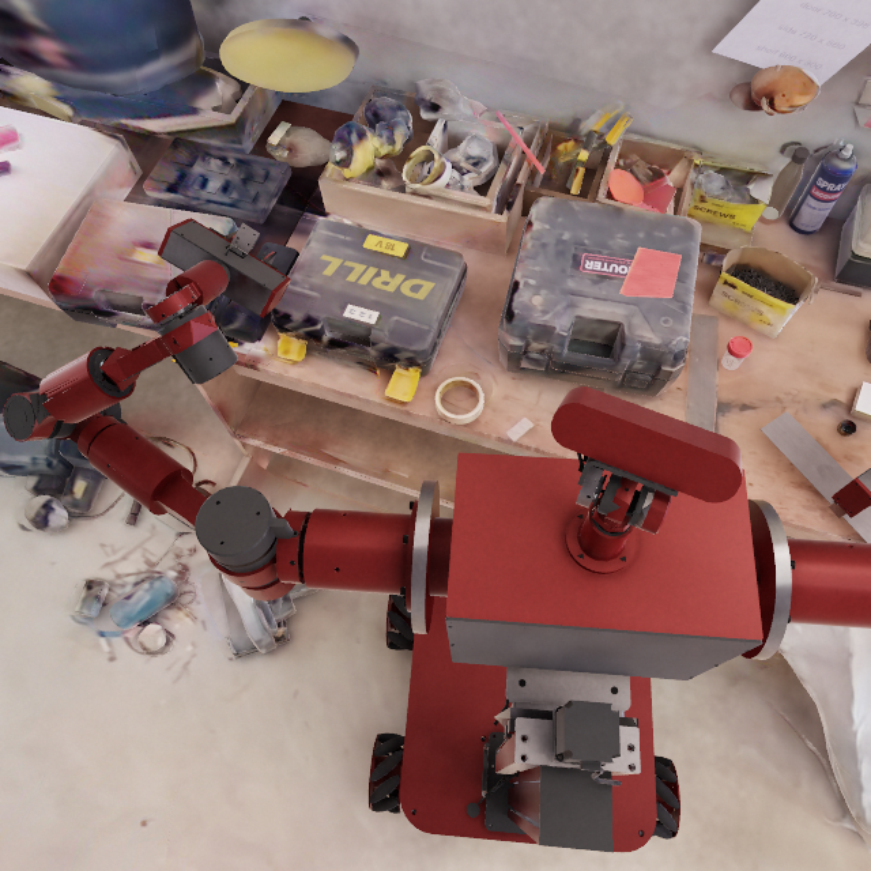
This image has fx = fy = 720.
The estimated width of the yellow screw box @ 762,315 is 0.5ft.
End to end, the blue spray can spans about 0.7ft.
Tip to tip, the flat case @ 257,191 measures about 1.0ft.
